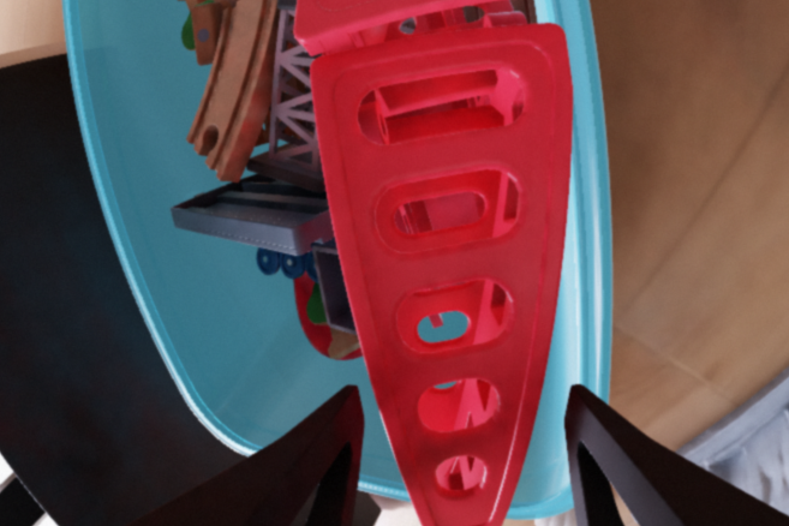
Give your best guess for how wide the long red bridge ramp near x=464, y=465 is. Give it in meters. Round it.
0.04
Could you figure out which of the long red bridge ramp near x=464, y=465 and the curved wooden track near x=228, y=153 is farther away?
curved wooden track
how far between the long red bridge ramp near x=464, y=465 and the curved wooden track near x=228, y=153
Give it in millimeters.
156
